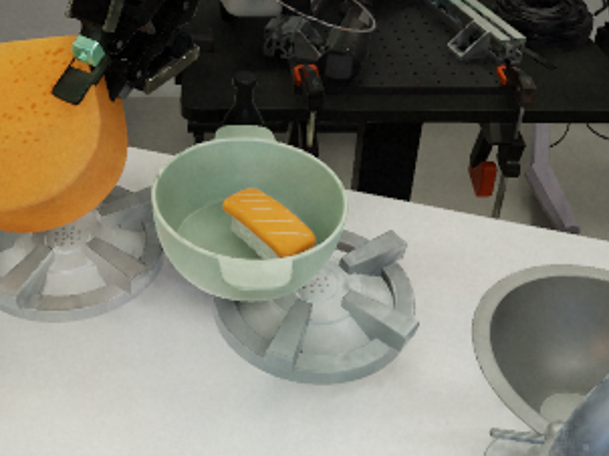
how about the orange toy at 263,222, is it farther than 110 centimeters from the camera
[a] No [b] Yes
[a]
distance from camera to the mint green container at 188,198?
[a] 91.8 centimeters [b] 268.8 centimeters [c] 53.6 centimeters [d] 157.1 centimeters
[c]
If I'm looking through this camera, how far away is the orange block at 13,138?
[a] 16.4 centimeters [b] 28.1 centimeters [c] 47.9 centimeters
[c]
closest to cam between point 263,73 and point 513,360?
[a] point 513,360 [b] point 263,73
[a]
What depth would a depth sensor at the camera report for point 178,122?
[a] 48.1 centimeters [b] 105.4 centimeters [c] 231.0 centimeters
[c]
Tell me which of point 547,289 and point 188,69 sits nearer to the lens.
[a] point 188,69 [b] point 547,289
[b]
